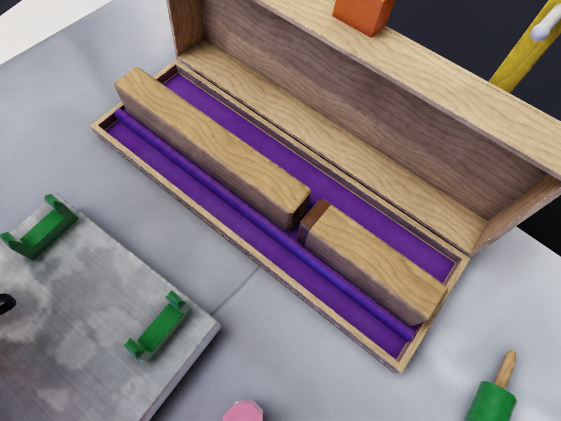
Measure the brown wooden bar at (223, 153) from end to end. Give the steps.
Real size ≈ 14.9 cm
Edges: (122, 77), (303, 213)
Size in the image = sqrt((303 - 122)^2 + (213 - 77)^2) = 226 px
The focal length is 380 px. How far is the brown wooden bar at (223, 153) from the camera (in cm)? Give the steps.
Distance = focal length * real size / size in the image = 380 * 14.9 / 226 = 25.1 cm
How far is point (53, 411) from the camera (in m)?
0.183
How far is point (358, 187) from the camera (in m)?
0.252
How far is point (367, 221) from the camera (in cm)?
25.1
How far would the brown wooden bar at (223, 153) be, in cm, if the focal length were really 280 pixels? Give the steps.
Distance = focal length * real size / size in the image = 280 * 14.9 / 226 = 18.5 cm
